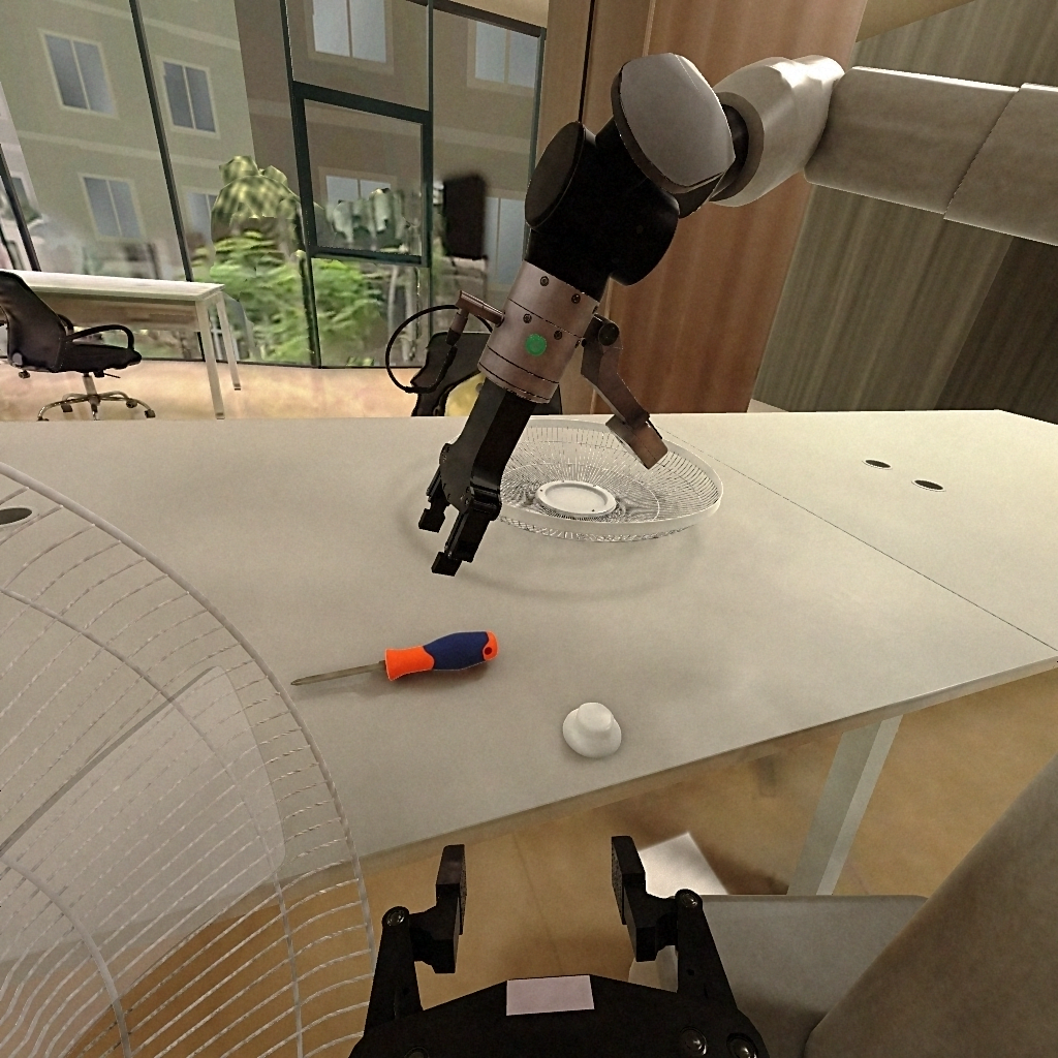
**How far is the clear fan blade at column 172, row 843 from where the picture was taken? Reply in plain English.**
The distance from the camera to the clear fan blade at column 172, row 843 is 16.4 centimeters.

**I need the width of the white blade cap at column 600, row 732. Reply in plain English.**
The estimated width of the white blade cap at column 600, row 732 is 4.3 centimeters.

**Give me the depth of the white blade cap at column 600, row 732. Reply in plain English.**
The range from the camera to the white blade cap at column 600, row 732 is 41.7 centimeters.

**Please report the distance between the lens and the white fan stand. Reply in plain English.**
The picture puts the white fan stand at a depth of 21.3 centimeters.

